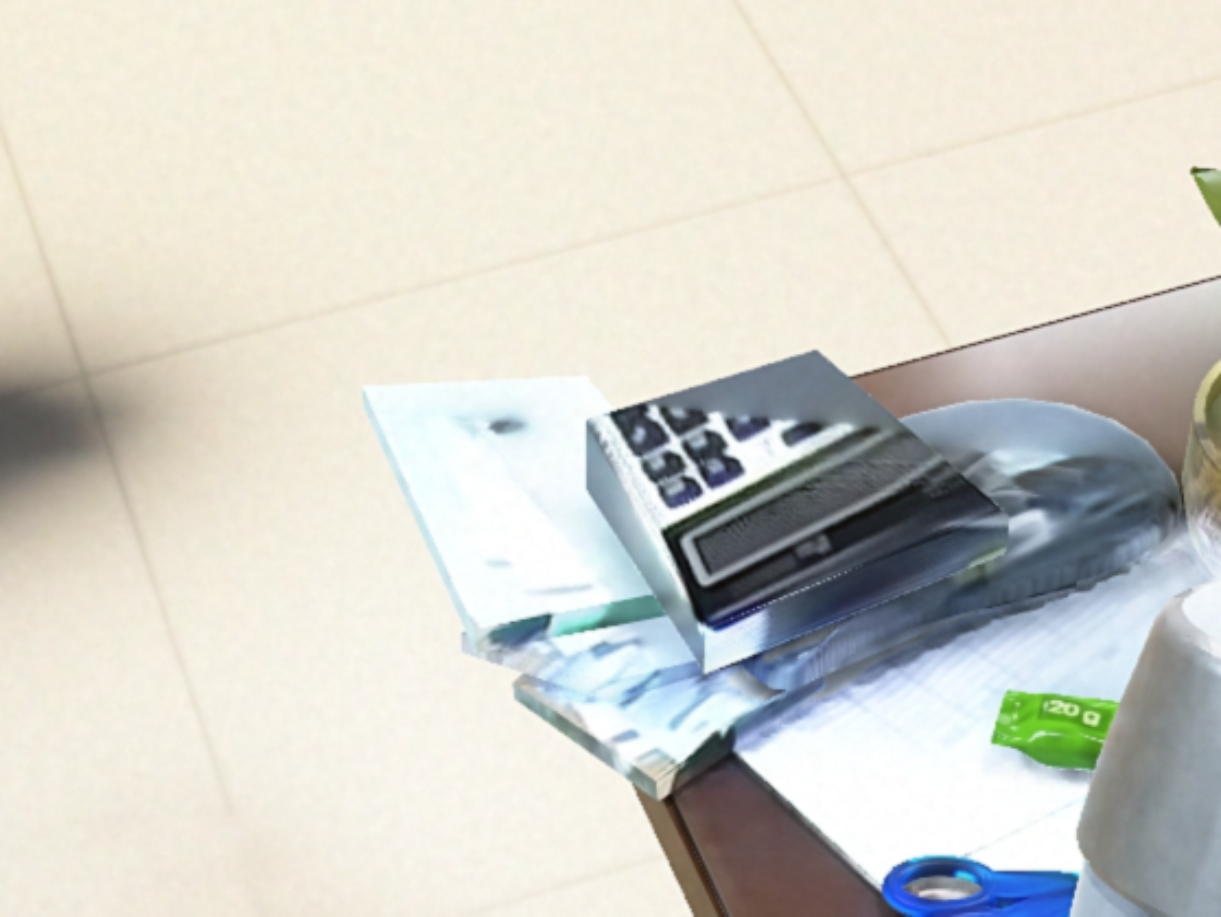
(1) check: width of the desk calculator < 0.07 m?
a) Yes b) No
Solution: b
